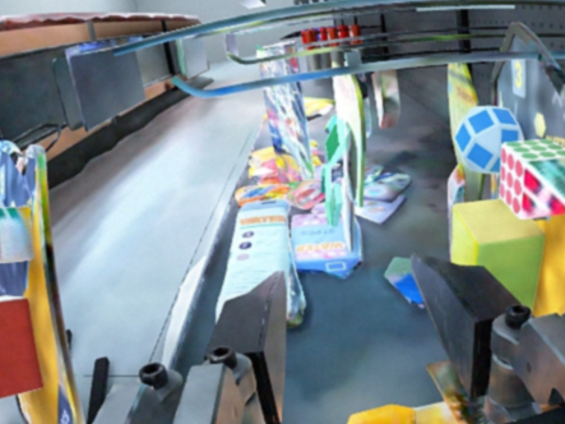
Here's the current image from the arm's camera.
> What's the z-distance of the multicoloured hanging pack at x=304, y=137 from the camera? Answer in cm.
61.2cm.
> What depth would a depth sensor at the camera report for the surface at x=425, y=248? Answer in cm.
49.9cm.
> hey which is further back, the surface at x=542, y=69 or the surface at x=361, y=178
The surface at x=361, y=178.
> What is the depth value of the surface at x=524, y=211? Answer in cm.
18.1cm.
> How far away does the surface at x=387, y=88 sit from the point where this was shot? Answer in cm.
66.0cm.
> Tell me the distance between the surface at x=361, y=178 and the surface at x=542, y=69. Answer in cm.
19.8cm.
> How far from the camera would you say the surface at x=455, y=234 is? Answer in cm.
25.6cm.
